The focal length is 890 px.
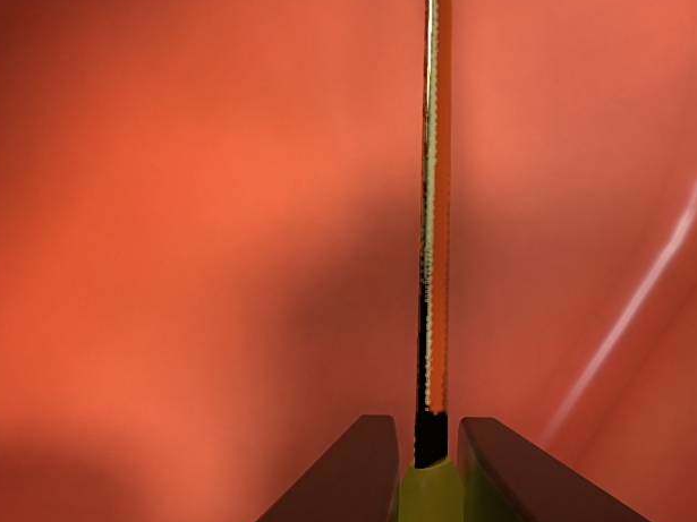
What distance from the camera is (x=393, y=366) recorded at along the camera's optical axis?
5.85 inches

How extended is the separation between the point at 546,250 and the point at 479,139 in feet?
0.077

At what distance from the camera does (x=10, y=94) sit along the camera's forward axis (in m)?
0.120

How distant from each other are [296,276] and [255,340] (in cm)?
1.2

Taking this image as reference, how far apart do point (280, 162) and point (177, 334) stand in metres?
0.031

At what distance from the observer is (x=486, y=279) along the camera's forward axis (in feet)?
0.490

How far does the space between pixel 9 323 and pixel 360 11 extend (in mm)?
68

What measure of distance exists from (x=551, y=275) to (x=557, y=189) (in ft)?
0.049

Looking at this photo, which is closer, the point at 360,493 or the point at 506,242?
the point at 360,493

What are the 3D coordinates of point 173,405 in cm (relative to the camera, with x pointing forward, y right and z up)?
(13.9, -2.7, -2.3)

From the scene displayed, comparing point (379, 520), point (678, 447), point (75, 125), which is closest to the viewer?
point (379, 520)

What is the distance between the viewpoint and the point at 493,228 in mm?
147

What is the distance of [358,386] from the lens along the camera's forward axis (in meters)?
0.148

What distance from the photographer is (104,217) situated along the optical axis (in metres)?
0.128

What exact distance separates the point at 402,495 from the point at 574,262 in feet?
0.230

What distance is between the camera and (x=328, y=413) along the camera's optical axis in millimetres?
147

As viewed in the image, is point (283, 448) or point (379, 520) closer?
point (379, 520)

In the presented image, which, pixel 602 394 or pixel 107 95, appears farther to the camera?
pixel 602 394

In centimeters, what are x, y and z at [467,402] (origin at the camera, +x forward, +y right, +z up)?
(15.4, 2.1, -2.4)

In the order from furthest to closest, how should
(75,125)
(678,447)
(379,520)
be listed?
(678,447) > (75,125) > (379,520)

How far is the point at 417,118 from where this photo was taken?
0.138 meters

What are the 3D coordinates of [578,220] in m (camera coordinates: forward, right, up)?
(0.151, 0.039, 0.007)

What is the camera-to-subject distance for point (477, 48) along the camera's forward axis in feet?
0.451
